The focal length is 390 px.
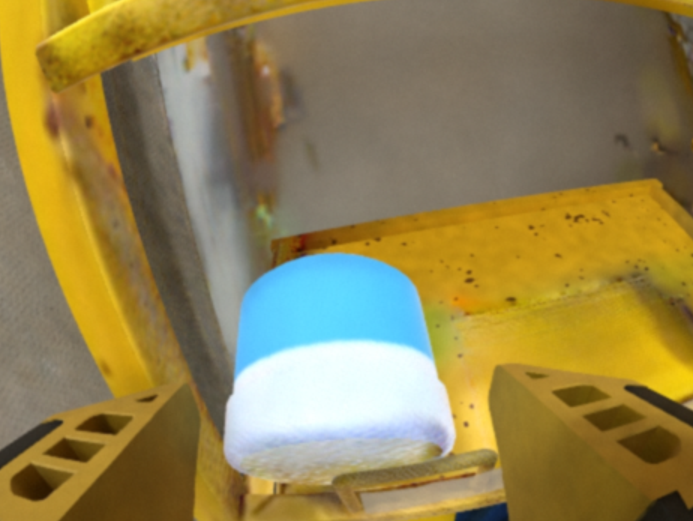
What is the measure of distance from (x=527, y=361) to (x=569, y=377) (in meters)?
0.093

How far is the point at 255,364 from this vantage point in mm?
86

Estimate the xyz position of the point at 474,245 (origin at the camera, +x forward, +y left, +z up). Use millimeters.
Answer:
(228, -77, 9)

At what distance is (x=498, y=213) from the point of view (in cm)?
24.3

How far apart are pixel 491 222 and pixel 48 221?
0.236 metres

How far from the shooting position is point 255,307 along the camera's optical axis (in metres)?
0.098

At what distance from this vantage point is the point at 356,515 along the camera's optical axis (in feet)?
0.365

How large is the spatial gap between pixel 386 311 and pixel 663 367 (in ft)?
0.499

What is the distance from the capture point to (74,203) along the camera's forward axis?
6.9cm

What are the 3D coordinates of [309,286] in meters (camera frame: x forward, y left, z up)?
(0.094, 0.009, -0.006)

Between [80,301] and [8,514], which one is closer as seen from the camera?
[8,514]

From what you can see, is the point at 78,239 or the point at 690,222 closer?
the point at 78,239

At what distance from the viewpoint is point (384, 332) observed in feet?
0.286

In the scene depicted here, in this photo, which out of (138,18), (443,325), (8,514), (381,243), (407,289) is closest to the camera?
(8,514)

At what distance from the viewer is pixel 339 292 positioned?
9.2 cm

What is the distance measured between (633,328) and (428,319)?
0.357 ft

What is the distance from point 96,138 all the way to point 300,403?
0.241ft

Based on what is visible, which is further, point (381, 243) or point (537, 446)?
point (381, 243)

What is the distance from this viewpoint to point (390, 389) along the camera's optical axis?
75 mm

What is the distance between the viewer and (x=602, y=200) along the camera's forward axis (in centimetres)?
24.0

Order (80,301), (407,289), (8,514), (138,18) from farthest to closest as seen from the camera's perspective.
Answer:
(407,289) → (80,301) → (138,18) → (8,514)

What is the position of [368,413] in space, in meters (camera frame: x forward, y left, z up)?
(0.070, -0.004, -0.029)

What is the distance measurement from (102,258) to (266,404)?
0.048m
